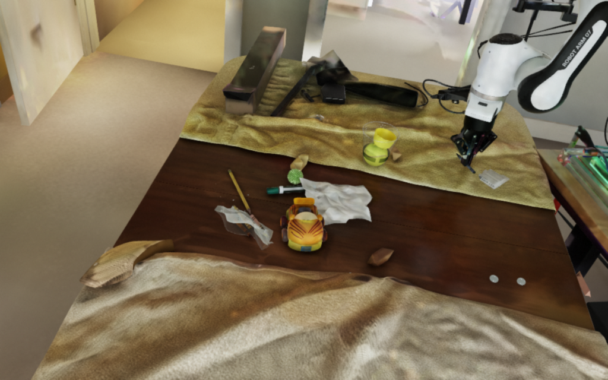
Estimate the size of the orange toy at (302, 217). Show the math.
True size ≈ 12.6 cm
Endpoints: (300, 197), (306, 251)
Size in pixels = √((306 - 300)² + (251 - 197)²) = 54 px
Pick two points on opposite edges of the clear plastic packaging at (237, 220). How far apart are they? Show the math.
True size ≈ 13.8 cm
Endpoints: (215, 208), (270, 239)
Size in pixels = √((270 - 215)² + (239 - 208)²) = 63 px
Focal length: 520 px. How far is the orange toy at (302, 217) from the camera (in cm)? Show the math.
Distance = focal length × true size / size in pixels = 520 × 12.6 / 54 = 121.3 cm
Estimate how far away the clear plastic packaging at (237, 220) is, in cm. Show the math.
Distance = focal length × true size / size in pixels = 520 × 13.8 / 63 = 113.9 cm
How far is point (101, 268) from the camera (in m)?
1.009
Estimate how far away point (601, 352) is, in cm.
100.7
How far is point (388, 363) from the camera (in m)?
0.937
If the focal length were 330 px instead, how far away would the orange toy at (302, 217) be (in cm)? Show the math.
Distance = focal length × true size / size in pixels = 330 × 12.6 / 54 = 77.0 cm
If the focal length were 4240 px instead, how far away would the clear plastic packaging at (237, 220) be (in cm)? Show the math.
Distance = focal length × true size / size in pixels = 4240 × 13.8 / 63 = 928.8 cm
